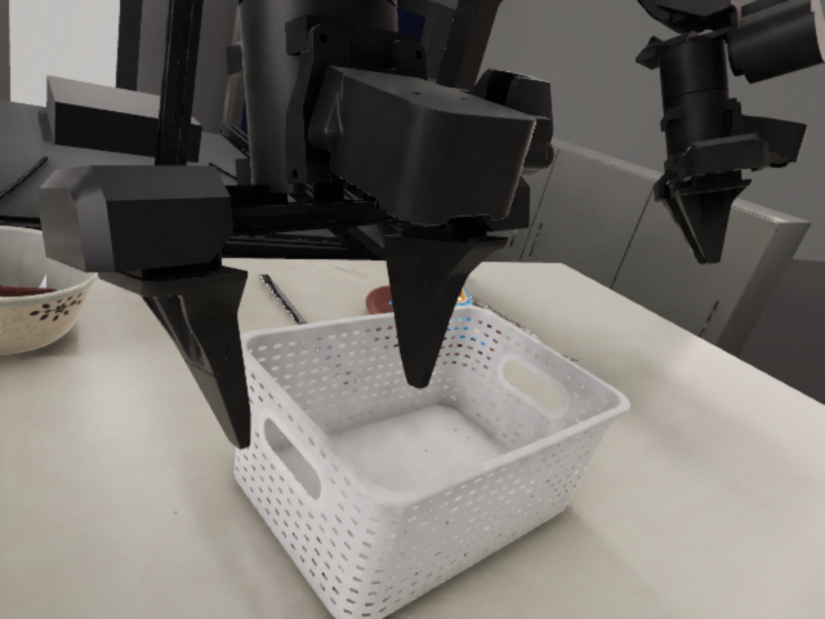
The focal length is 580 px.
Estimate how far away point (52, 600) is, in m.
0.252
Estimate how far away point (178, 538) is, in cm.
29.8
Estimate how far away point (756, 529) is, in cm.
43.7
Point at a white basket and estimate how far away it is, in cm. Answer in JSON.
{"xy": [395, 499], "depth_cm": 23.3}
